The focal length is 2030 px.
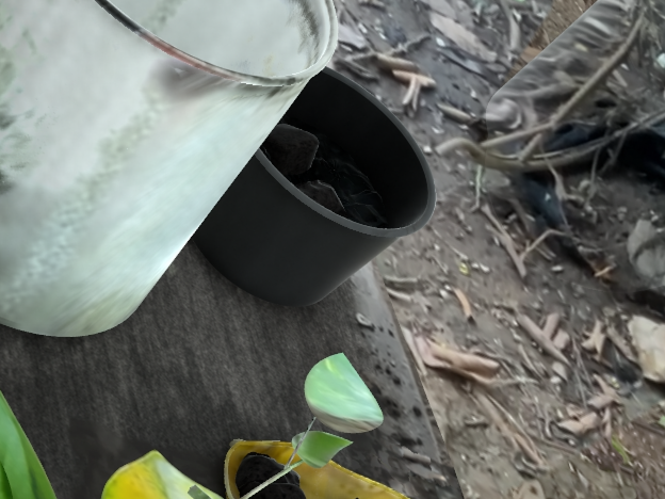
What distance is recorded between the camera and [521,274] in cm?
283.0

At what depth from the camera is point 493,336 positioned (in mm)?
2674

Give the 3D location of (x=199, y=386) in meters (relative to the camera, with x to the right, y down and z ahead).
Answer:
(-0.074, 0.076, 1.135)

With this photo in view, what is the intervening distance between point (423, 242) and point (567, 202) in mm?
226

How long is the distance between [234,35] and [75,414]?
0.231 m

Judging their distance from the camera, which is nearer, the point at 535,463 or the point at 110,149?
the point at 110,149

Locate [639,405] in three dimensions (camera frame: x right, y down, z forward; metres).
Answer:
(0.416, 0.211, 2.752)

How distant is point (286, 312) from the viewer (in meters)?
1.224

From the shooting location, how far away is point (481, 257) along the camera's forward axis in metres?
2.795

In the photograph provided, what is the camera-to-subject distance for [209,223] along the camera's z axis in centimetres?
120.1

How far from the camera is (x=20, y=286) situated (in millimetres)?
1057

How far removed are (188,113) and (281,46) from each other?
0.130 metres

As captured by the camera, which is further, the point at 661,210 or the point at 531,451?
the point at 661,210

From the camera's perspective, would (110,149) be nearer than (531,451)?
Yes

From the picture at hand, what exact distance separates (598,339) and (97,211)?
1862mm

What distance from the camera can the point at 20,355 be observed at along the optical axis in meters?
1.071

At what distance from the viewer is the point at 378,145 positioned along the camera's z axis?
1.268m
